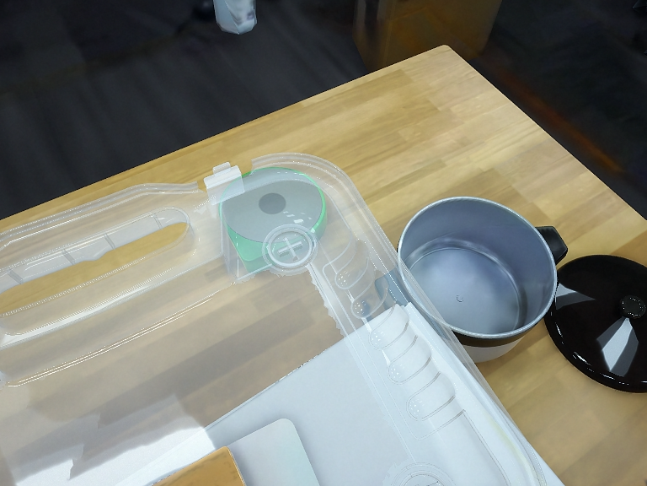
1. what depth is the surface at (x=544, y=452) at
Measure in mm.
From where the picture was taken, the surface at (x=544, y=452) is about 359 millimeters away.
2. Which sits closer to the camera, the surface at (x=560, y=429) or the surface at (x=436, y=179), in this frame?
Checking the surface at (x=560, y=429) against the surface at (x=436, y=179), the one with less depth is the surface at (x=560, y=429).
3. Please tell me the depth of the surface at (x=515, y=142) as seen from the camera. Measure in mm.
The surface at (x=515, y=142) sits 527 millimeters from the camera.
